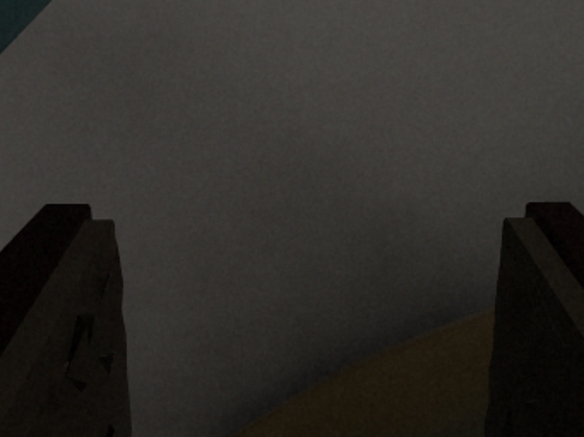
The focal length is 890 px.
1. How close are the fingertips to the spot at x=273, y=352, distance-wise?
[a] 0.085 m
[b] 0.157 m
a
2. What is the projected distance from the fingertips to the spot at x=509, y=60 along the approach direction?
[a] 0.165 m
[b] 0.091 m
b
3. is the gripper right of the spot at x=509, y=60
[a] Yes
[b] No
b
